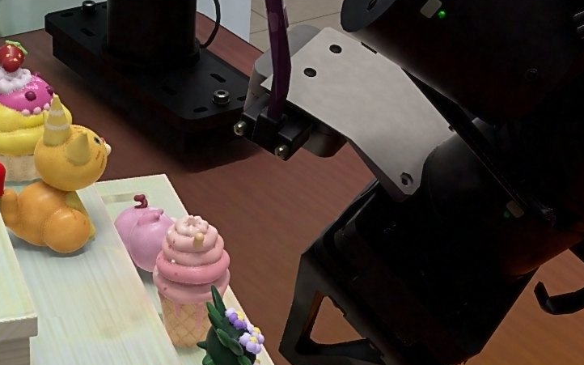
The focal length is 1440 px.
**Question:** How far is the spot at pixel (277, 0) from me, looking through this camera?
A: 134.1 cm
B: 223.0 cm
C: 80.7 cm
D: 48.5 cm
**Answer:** D

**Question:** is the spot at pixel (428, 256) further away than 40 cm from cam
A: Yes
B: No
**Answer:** A

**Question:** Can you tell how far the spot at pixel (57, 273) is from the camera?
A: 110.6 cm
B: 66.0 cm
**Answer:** B

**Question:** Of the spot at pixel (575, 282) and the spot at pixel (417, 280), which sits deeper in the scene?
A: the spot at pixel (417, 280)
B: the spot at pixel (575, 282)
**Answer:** B

